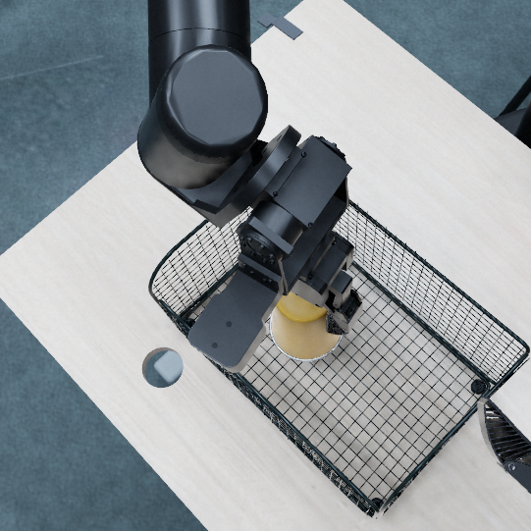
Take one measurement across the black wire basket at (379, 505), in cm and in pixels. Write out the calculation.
True size ≈ 22.8 cm
Opposite edges: (290, 440), (442, 273)
Apparent size = √((442 - 290)² + (440 - 273)²) = 226 px
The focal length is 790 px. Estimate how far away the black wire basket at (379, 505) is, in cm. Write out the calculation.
Distance from the camera = focal length · true size / apparent size = 790 · 22.8 / 226 = 79.7 cm
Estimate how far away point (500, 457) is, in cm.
57.1
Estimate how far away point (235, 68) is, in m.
0.528
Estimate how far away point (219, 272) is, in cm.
92.9
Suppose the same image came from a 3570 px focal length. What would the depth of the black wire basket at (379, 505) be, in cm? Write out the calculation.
Distance from the camera = focal length · true size / apparent size = 3570 · 22.8 / 226 = 360.2 cm
